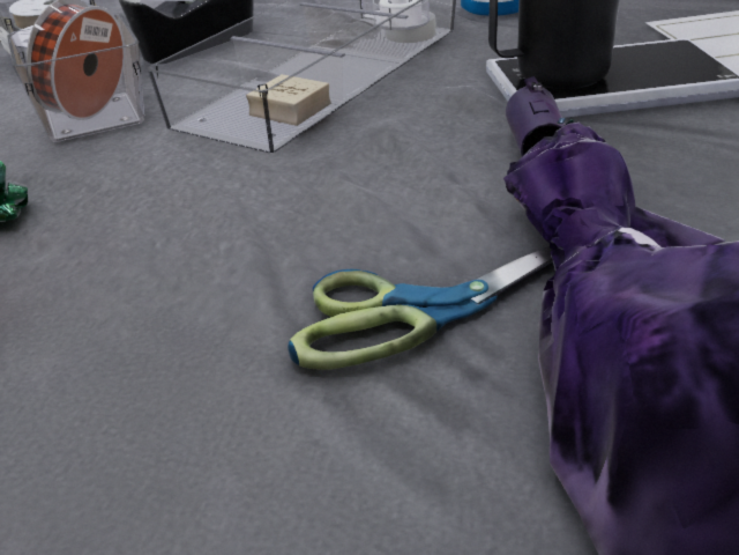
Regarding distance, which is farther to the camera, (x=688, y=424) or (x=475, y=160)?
(x=475, y=160)

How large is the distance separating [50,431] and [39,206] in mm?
252

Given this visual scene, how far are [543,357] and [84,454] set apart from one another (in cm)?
22.9

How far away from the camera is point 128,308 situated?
0.493 m

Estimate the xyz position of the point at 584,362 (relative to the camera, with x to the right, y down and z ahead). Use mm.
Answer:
(94, 37, 352)

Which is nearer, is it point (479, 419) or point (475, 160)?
point (479, 419)

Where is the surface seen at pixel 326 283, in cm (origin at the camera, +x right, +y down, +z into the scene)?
(-2.6, 0.4, 48.8)

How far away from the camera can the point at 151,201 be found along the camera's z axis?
0.605 m

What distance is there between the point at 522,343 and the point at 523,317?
0.92 inches

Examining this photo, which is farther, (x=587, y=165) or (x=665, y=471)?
(x=587, y=165)

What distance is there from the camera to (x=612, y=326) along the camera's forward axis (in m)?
0.343

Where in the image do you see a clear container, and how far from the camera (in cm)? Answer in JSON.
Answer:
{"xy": [229, 68], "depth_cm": 75.5}

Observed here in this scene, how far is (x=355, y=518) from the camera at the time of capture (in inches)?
13.96

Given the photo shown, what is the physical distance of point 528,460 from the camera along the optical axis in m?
0.375

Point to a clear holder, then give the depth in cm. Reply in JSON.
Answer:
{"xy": [88, 101], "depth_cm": 68.1}

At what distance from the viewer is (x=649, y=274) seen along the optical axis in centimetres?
36.6

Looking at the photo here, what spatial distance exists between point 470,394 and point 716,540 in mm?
140

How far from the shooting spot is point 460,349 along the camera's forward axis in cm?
44.3

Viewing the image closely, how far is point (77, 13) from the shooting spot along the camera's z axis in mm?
664
